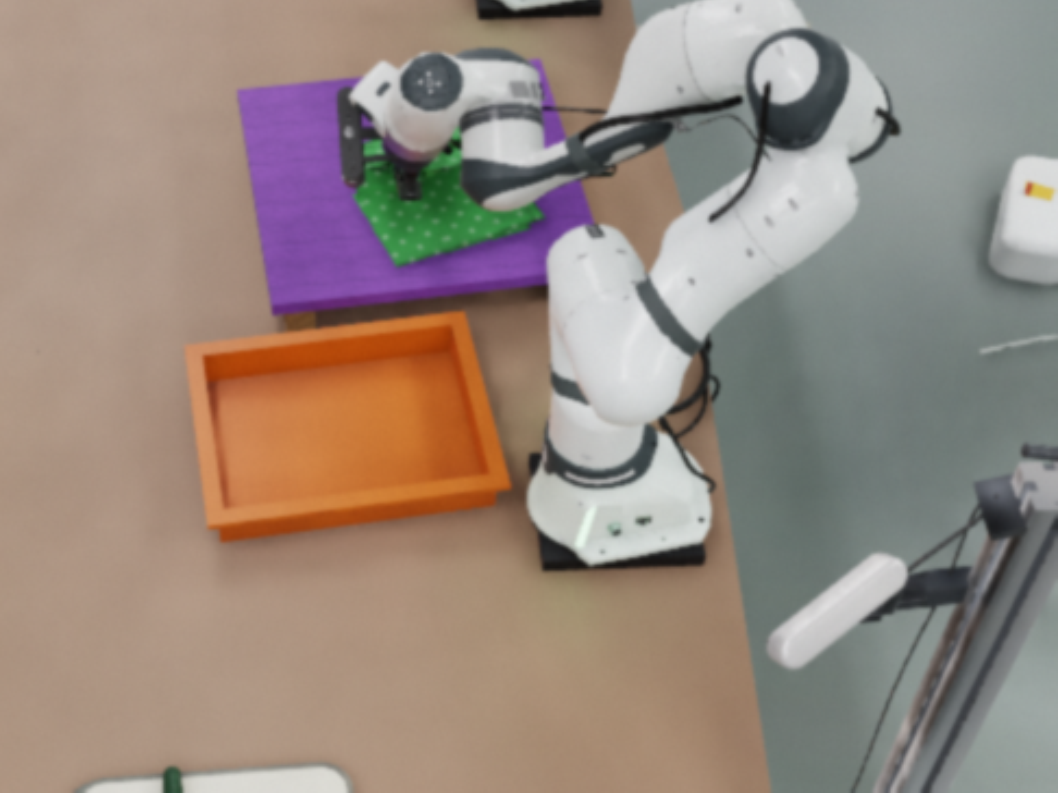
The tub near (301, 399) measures 1.2 feet across.
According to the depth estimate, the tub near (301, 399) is 7.8 feet from the camera.
